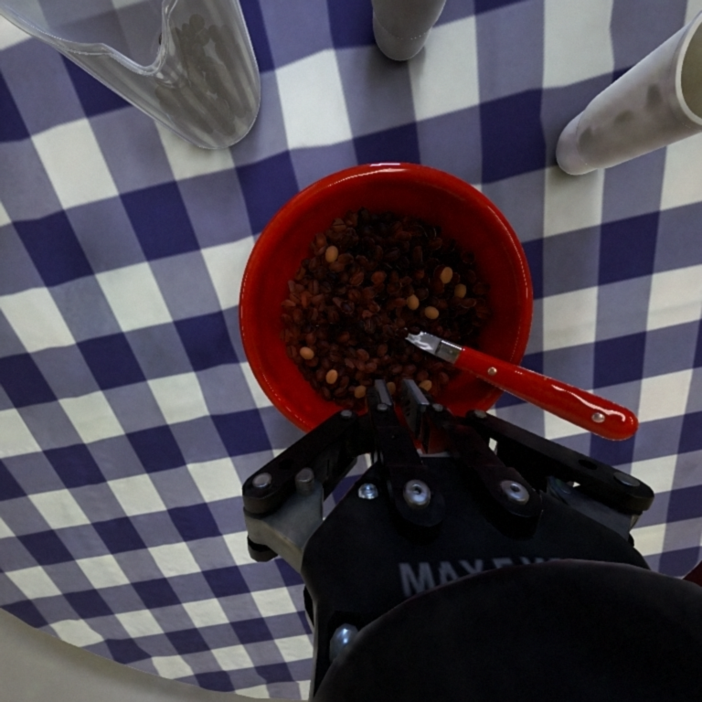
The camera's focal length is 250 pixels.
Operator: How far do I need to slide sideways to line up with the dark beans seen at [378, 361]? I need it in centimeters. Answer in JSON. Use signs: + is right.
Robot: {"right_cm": -0.8}
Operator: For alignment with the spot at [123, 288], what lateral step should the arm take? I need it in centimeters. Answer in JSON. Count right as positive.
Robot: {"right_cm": -19.7}
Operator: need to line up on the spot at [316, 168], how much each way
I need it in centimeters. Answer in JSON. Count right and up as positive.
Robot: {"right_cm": -5.0, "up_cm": 14.4}
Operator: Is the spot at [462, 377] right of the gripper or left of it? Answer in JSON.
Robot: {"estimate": "right"}
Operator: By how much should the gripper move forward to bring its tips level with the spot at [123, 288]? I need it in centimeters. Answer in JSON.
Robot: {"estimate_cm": 4.0}
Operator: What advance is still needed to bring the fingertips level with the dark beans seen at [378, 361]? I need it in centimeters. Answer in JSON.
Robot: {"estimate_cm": 1.1}
